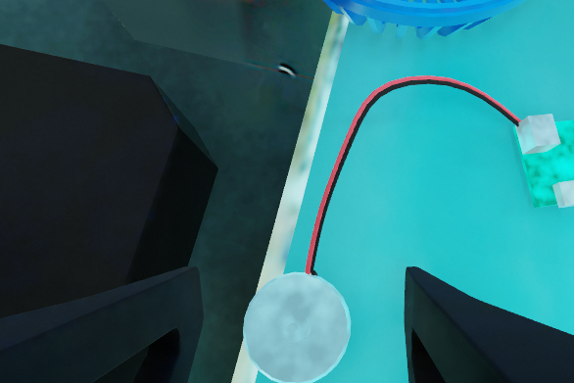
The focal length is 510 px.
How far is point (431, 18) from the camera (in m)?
0.115
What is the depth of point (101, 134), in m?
0.662
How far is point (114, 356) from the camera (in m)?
0.076
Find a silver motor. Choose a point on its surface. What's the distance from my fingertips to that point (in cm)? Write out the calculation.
Where the fingertips would meet: at (303, 293), depth ≈ 11.4 cm
Silver motor: at (310, 337), depth ≈ 11.3 cm
Forward = object depth - fingertip depth = 11.3 - 11.4 = -0.1 cm
Right of the fingertips ≈ 0.2 cm
Down from the fingertips ≈ 0.9 cm
Straight-line distance = sqrt(forward^2 + right^2 + down^2) = sqrt((-0.1)^2 + 0.2^2 + 0.9^2) = 0.9 cm
